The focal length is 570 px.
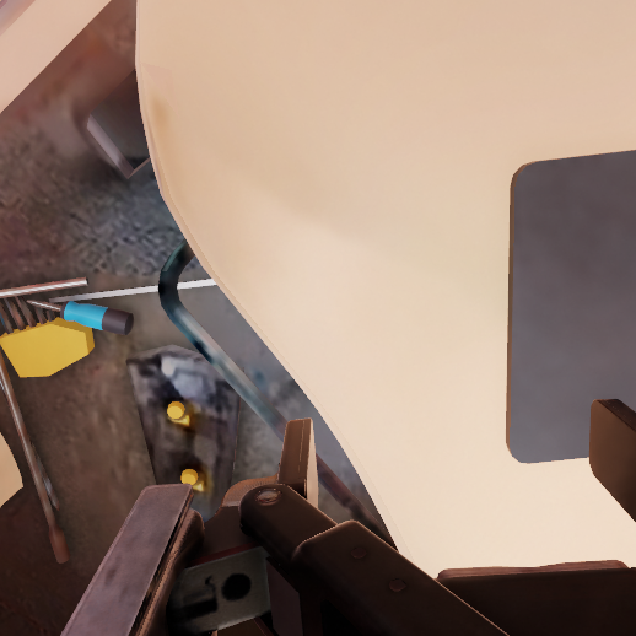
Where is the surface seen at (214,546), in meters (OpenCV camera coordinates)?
(-0.019, 0.043, 0.108)

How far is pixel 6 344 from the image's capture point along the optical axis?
0.495m

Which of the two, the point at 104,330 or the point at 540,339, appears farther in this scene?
the point at 104,330

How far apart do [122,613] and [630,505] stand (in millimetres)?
116

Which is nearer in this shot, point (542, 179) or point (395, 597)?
point (395, 597)

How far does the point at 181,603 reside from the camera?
4.13 inches

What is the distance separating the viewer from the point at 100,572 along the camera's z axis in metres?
0.089

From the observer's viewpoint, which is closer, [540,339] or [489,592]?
[489,592]

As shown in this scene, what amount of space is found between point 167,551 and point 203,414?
16.64 inches

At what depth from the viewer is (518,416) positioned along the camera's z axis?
228mm

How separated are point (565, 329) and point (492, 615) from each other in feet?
0.518

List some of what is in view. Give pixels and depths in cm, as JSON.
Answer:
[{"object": "short blue screwdriver", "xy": [100, 317], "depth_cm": 48.0}, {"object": "dark grey rectangular slab", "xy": [628, 237], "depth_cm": 20.9}]

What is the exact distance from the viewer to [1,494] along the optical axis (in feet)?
1.802

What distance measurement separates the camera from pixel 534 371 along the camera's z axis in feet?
0.731

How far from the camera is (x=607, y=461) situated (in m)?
0.147

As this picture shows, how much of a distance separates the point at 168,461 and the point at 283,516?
44.8 cm

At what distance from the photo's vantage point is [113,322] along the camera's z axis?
1.571 feet

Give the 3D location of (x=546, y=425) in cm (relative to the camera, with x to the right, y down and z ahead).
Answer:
(9.2, 4.3, 22.9)
